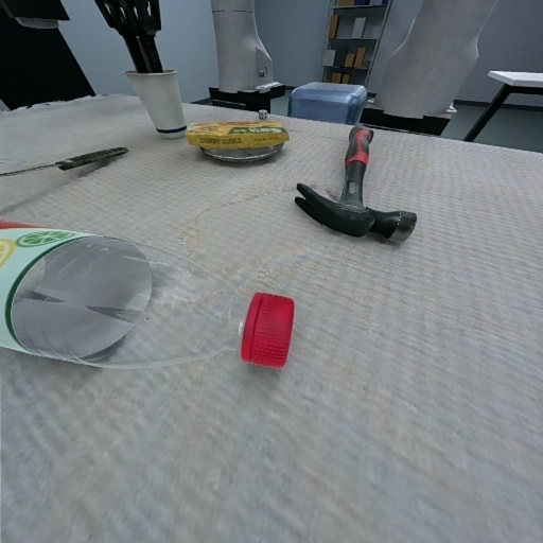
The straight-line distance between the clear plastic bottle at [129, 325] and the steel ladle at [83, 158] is 32.0 cm.
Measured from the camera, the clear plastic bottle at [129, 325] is 6.2 cm away.
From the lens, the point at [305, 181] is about 23.2 cm away.
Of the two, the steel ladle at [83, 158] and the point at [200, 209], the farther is the steel ladle at [83, 158].
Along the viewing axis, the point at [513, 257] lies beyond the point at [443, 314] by 3.3 cm.
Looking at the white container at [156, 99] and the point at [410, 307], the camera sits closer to the point at [410, 307].
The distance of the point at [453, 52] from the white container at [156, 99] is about 51.3 cm.
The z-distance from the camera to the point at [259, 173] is 24.7 cm.
